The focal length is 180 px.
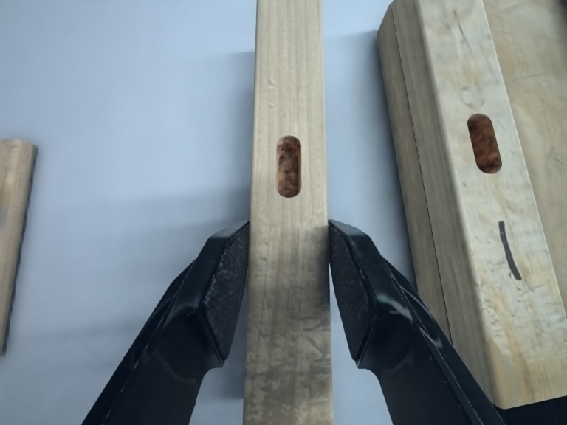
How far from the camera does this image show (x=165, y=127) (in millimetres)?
134

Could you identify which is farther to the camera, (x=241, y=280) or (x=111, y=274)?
(x=111, y=274)

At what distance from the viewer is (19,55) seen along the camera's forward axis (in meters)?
0.14

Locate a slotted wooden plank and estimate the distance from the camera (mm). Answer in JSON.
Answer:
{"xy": [298, 215], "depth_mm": 80}

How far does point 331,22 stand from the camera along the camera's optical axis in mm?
142

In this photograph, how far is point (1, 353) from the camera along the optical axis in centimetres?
11.5

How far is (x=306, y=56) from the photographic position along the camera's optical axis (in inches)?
3.59

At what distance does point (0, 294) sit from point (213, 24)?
23.2 cm

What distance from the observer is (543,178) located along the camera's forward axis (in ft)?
0.33

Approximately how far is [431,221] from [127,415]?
0.12m

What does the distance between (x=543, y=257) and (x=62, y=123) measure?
291 mm

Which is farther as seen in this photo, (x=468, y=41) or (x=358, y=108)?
(x=358, y=108)

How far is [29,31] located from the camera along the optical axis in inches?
5.84

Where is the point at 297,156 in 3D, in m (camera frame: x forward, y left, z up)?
(0.098, -0.008, 0.030)

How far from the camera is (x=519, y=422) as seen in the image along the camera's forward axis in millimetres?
73

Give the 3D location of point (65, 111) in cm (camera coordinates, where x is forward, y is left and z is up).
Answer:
(13.7, 16.3, 7.5)

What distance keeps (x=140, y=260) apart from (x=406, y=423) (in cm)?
14.5

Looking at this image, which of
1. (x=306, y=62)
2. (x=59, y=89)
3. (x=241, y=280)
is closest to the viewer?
(x=241, y=280)
